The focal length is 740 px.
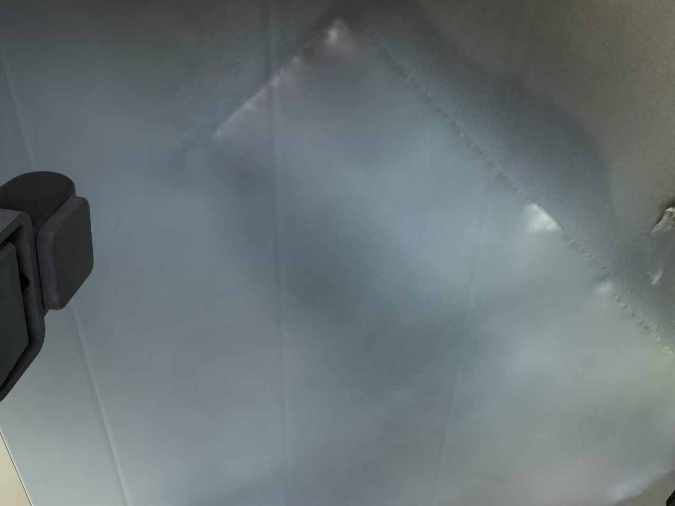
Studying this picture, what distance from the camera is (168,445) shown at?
322 millimetres

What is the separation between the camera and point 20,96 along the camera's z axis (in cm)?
21.3

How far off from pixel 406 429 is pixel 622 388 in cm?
10.4

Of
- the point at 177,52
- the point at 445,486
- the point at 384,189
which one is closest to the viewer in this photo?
the point at 177,52

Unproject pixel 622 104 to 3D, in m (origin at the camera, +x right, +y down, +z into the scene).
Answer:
(0.096, -0.050, 0.247)

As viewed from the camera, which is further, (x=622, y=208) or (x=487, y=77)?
(x=622, y=208)

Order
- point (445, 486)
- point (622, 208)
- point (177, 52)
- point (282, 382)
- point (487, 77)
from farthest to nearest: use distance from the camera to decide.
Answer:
1. point (445, 486)
2. point (282, 382)
3. point (622, 208)
4. point (487, 77)
5. point (177, 52)

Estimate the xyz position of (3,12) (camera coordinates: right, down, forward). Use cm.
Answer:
(-8.9, -6.5, 19.8)

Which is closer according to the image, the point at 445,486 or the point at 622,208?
the point at 622,208

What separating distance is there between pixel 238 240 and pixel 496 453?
0.187 metres

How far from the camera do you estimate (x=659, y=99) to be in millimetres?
249

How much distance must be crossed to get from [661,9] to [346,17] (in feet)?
0.324

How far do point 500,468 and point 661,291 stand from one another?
0.125 metres

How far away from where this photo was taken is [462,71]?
0.756ft

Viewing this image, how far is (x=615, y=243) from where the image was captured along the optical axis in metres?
0.287

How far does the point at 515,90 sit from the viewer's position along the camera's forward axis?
238 mm

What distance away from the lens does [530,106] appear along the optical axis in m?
0.242

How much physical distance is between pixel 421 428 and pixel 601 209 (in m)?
0.133

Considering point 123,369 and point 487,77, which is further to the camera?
point 123,369

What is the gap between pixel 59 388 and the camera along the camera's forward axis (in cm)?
29.0

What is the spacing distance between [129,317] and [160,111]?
0.283 feet

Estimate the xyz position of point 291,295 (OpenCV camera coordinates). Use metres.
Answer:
(-0.017, 0.016, 0.278)

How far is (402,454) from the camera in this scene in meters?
0.353
